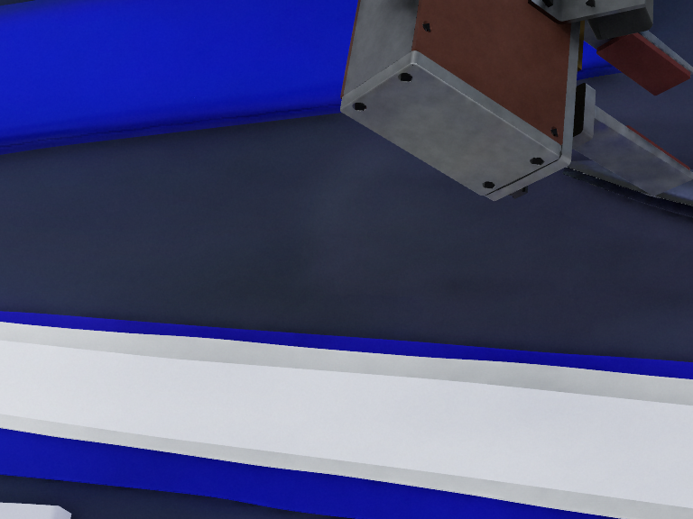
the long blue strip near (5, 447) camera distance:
66cm
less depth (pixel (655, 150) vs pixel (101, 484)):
pixel (655, 150)
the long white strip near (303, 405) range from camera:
63cm
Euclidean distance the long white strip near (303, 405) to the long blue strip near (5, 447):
17cm
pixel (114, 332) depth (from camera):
68cm
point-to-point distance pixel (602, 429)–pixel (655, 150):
14cm
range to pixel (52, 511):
62cm
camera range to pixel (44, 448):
65cm
